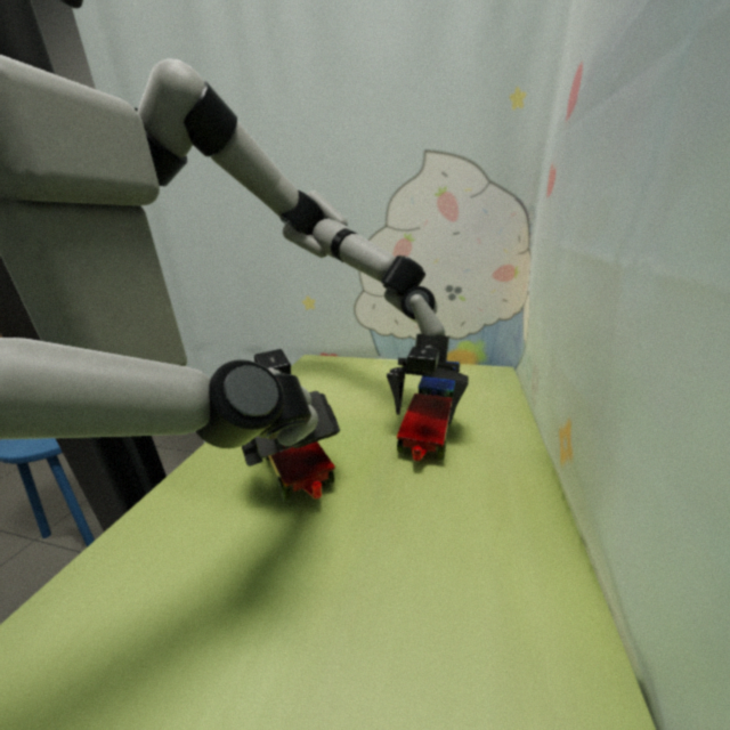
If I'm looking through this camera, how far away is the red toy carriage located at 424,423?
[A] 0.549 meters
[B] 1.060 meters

[A] 0.549 meters

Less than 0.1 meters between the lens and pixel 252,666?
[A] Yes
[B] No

[B] No

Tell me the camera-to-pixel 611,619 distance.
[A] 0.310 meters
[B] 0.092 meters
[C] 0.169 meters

[A] 0.310 meters

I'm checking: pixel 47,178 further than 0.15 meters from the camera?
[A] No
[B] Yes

[B] Yes

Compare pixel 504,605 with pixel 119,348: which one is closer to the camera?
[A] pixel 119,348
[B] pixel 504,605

[B] pixel 504,605

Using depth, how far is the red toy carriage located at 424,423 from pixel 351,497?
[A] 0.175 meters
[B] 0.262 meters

[A] 0.175 meters

